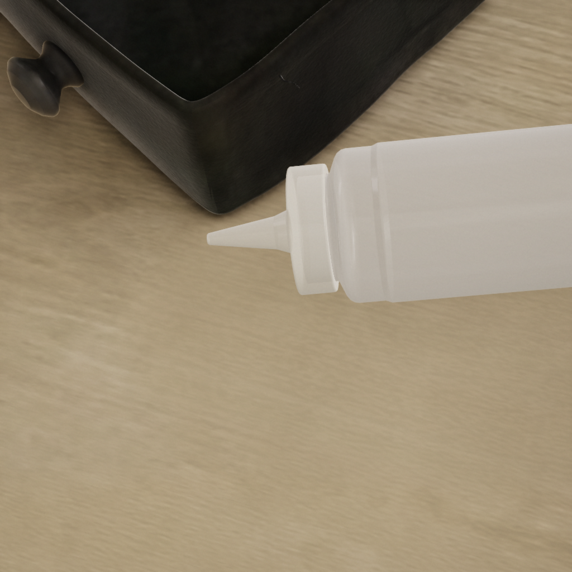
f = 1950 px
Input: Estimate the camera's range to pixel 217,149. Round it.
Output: 61 cm.
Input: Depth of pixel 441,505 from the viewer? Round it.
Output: 60 cm.
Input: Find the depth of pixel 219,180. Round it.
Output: 63 cm.
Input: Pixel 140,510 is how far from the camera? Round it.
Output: 61 cm.
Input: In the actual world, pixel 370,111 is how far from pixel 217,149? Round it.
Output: 7 cm.
